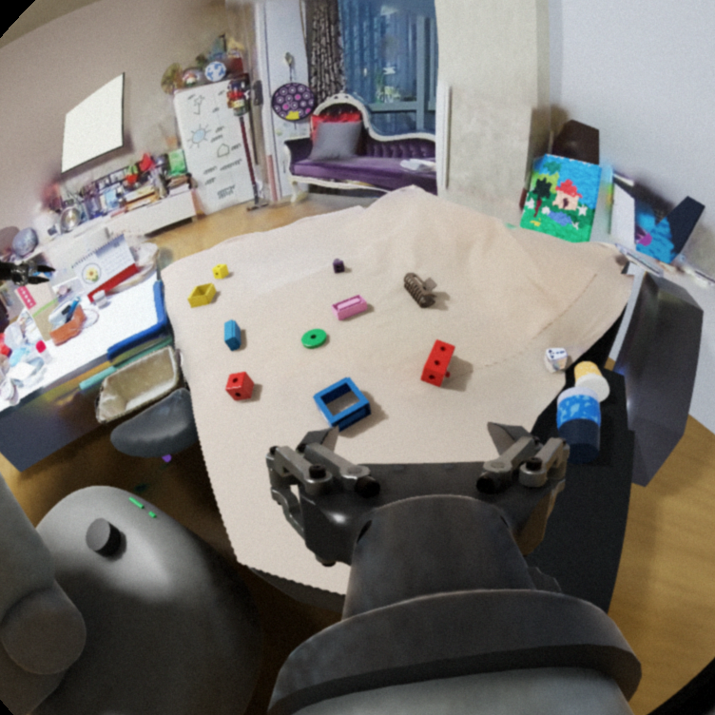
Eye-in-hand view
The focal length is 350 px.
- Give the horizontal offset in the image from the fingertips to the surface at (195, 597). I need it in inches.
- 11.5 inches left.
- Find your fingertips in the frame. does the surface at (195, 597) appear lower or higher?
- Lower.
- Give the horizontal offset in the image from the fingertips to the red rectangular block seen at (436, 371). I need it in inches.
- 2.0 inches right.
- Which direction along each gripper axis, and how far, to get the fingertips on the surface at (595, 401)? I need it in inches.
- 12.6 inches right, 2.4 inches down, 11.1 inches forward.
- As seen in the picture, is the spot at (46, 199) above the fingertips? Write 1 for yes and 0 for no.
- 1.
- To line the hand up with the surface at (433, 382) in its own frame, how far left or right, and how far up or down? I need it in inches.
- 1.9 inches right, 1.4 inches down.
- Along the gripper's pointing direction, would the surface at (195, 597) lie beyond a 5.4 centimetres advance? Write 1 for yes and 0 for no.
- 1
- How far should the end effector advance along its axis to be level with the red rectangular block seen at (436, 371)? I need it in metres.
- 0.311 metres.
